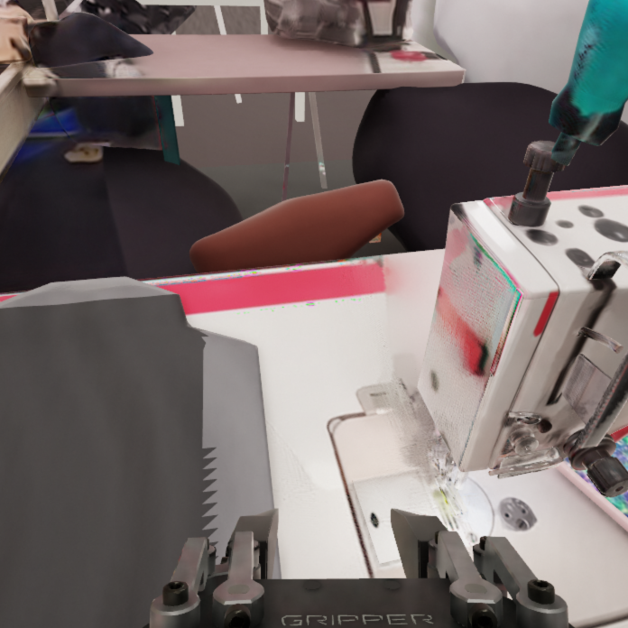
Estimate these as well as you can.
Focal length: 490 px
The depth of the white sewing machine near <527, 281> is nineteen centimetres.
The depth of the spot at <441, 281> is twenty-six centimetres.
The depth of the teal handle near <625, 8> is fifteen centimetres.
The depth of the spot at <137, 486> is thirty-six centimetres.
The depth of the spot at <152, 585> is thirty centimetres.
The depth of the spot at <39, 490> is thirty-five centimetres.
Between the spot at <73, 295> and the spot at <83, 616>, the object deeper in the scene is the spot at <73, 295>.
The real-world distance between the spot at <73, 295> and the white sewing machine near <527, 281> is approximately forty-eight centimetres.
